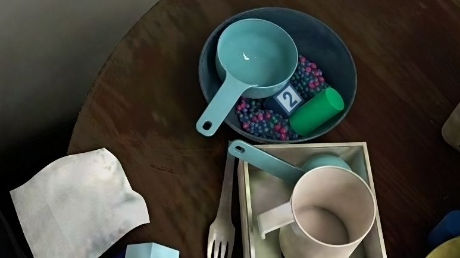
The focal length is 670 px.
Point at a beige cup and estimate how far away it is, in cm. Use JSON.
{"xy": [346, 227], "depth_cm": 70.7}
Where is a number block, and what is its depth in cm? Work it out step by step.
Pixel: (289, 96)
Opposite edges: (277, 92), (293, 111)
Size in pixels = √((293 − 277)² + (111 − 92)²) = 25 px
Actual size ≈ 2.8 cm
Distance = focal length × actual size / size in pixels = 670 × 2.8 / 25 = 75.0 cm
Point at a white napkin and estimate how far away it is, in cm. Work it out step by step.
Pixel: (89, 192)
Opposite edges: (27, 241), (126, 176)
Size in pixels = √((126 − 27)² + (241 − 176)²) = 118 px
Actual size ≈ 11.8 cm
Distance = focal length × actual size / size in pixels = 670 × 11.8 / 118 = 67.0 cm
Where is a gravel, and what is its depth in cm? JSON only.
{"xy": [264, 126], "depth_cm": 75.2}
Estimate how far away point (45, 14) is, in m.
1.396
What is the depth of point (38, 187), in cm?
71.0
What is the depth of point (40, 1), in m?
1.356
